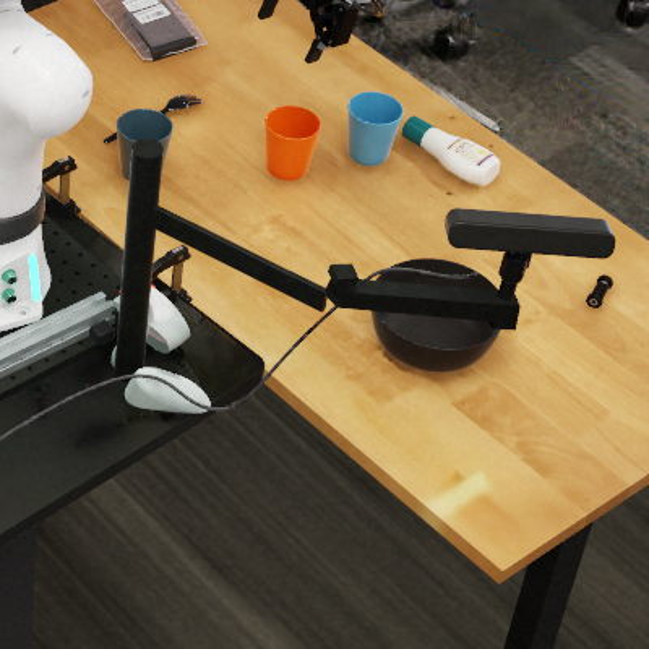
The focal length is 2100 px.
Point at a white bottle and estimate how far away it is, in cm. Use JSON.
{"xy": [484, 166], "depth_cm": 289.4}
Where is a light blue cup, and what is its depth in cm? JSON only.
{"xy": [369, 140], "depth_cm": 289.3}
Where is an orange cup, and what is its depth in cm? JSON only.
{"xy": [292, 122], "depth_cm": 290.3}
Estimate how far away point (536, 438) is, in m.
2.56
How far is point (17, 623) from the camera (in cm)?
258.8
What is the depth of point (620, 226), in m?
2.87
